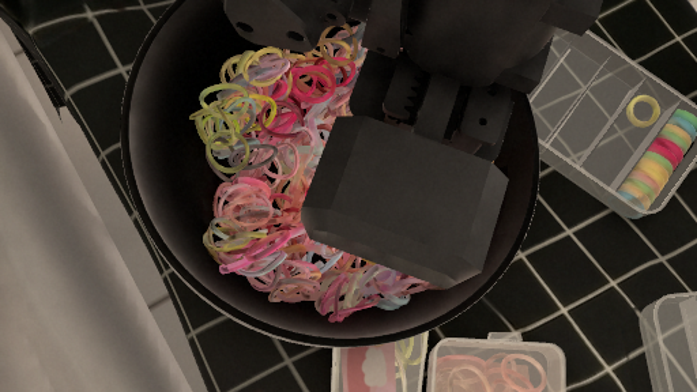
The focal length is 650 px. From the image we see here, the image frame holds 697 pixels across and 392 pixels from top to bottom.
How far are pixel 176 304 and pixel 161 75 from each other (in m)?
0.113

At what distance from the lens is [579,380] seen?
1.079 feet

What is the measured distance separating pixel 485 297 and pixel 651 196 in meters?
0.108

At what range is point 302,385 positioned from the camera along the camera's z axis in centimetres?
31.4

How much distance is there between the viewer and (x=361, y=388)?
0.986 feet

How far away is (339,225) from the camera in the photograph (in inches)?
8.01

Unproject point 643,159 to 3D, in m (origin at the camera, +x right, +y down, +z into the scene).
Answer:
(0.163, -0.020, 0.362)

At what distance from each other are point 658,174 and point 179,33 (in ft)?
0.854

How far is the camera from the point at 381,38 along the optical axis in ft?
0.700

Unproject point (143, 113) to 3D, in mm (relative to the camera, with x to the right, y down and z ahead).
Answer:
(-89, -36, 284)

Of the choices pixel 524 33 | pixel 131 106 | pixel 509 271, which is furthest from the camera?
pixel 509 271

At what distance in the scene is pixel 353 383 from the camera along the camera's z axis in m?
0.301

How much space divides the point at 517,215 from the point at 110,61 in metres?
0.227

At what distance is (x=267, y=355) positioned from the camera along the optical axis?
318 millimetres

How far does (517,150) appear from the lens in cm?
30.6

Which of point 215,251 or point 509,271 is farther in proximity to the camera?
point 509,271

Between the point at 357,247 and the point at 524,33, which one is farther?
the point at 357,247

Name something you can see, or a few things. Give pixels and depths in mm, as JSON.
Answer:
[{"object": "yellow rubber band", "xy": [656, 105], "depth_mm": 381}]
